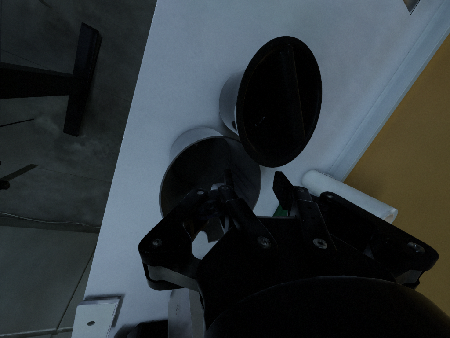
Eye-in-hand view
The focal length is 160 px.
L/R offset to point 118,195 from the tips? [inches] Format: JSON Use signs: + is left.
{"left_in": 10}
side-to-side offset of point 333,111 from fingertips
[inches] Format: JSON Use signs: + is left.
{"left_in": -11}
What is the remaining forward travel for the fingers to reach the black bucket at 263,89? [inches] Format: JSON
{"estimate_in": 10}
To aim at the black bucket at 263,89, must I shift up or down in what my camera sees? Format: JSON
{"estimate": "up"}
